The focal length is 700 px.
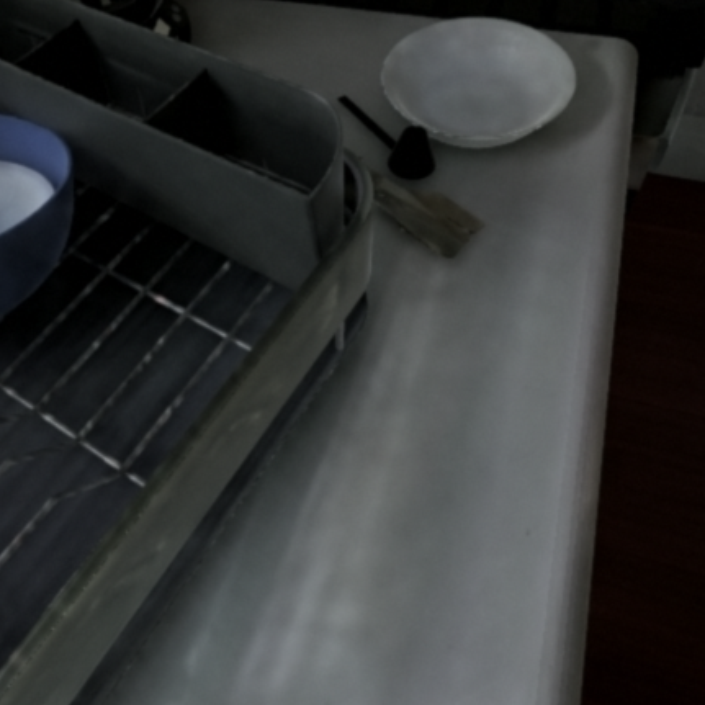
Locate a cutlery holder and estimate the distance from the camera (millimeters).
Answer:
(223,105), 357 millimeters

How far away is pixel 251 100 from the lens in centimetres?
34.1

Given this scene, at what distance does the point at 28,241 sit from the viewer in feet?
1.04

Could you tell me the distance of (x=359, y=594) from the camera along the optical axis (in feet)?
1.17

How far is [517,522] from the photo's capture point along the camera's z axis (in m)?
0.37

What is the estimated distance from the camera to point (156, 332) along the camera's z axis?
0.41m

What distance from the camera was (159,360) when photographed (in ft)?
1.30

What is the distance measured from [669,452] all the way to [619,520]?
168 millimetres

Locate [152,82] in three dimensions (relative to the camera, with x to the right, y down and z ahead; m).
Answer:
(-0.114, -0.154, 0.376)

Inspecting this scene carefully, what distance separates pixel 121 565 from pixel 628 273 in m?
1.47

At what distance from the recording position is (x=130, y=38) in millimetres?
355

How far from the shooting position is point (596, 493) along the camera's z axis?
387 mm

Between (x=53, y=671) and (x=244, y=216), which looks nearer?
(x=53, y=671)

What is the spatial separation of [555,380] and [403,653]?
0.16 m

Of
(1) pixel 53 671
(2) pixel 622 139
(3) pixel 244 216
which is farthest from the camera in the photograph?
(2) pixel 622 139

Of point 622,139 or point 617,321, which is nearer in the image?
point 622,139

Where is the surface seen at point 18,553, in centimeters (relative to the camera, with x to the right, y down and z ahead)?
(-16.2, 9.5, 34.6)

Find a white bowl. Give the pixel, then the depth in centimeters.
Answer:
(460, 59), 53.3 centimeters
